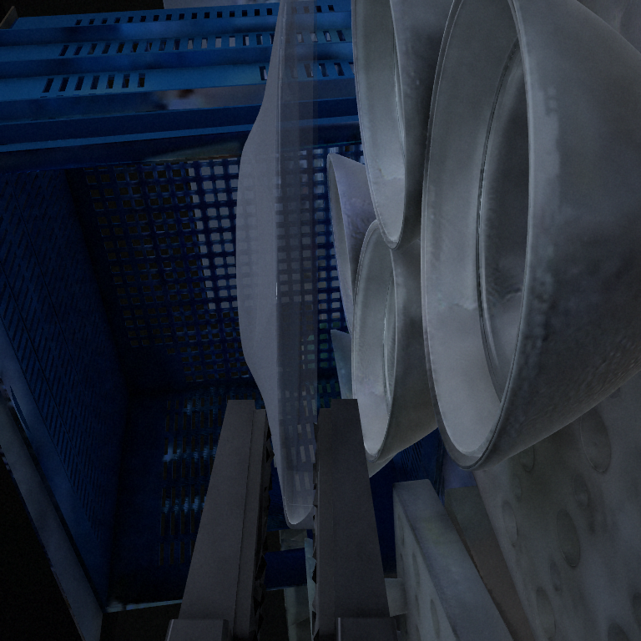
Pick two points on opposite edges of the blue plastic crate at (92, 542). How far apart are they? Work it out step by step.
Actual span ≈ 68.2 cm
Edge pixels: (139, 11), (139, 608)
Apparent span = 608 - 11 = 597 px
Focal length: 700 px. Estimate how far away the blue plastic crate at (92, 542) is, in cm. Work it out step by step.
Depth = focal length * actual span / apparent span = 700 * 68.2 / 597 = 80.0 cm
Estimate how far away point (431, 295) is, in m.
0.227
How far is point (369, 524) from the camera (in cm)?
10.0
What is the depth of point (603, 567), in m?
0.314
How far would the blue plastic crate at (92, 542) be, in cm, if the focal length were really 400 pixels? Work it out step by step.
Depth = focal length * actual span / apparent span = 400 * 68.2 / 597 = 45.7 cm
